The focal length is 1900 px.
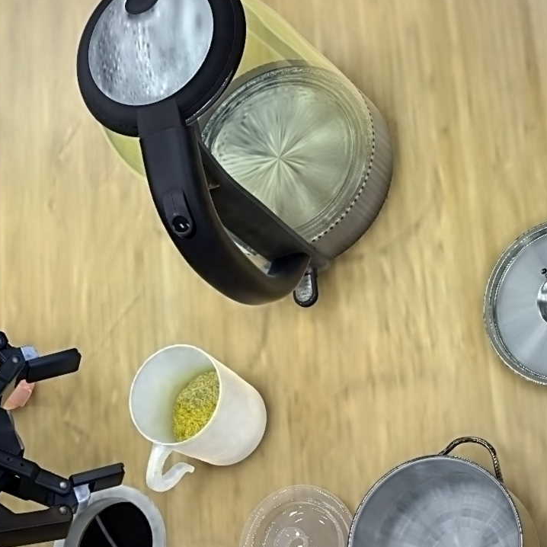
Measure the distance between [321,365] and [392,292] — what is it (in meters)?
0.07

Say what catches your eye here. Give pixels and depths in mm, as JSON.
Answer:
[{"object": "white mug", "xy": [155, 388], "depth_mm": 1354}, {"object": "electric kettle", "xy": [241, 153], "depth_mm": 1239}, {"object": "couscous", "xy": [200, 382], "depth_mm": 1376}]

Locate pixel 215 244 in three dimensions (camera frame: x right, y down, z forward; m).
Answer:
(-0.037, -0.019, 1.209)

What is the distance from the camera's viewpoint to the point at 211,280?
1.24m

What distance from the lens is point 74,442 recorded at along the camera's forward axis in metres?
1.44

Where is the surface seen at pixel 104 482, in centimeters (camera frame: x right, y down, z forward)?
(-11.2, 13.9, 126.8)

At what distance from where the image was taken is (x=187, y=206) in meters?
1.19

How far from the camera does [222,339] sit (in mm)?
1410

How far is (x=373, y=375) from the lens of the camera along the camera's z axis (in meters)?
1.35

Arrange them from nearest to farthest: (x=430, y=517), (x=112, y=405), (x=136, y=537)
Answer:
(x=430, y=517) < (x=112, y=405) < (x=136, y=537)

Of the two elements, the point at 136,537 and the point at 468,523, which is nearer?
the point at 468,523

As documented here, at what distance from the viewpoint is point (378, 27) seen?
1.44 m

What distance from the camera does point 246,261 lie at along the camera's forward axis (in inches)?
48.97

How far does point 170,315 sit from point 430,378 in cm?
22.0

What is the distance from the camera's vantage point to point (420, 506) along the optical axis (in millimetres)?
1298

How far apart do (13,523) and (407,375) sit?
0.976 feet

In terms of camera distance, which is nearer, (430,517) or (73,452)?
(430,517)

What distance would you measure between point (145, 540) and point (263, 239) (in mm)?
990
